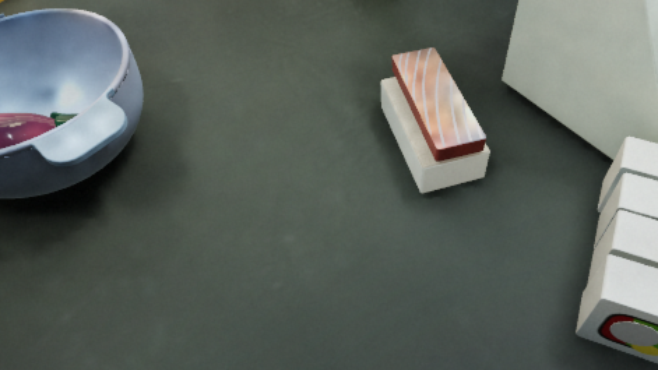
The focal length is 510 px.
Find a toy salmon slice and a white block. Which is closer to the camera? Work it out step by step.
Toy salmon slice: at (446, 129), depth: about 25.5 cm
White block: at (651, 191), depth: about 22.4 cm
Compare the depths: 22.4 < 25.5
Answer: white block
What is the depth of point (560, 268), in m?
0.244
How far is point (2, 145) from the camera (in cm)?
25.3
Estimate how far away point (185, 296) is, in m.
0.241
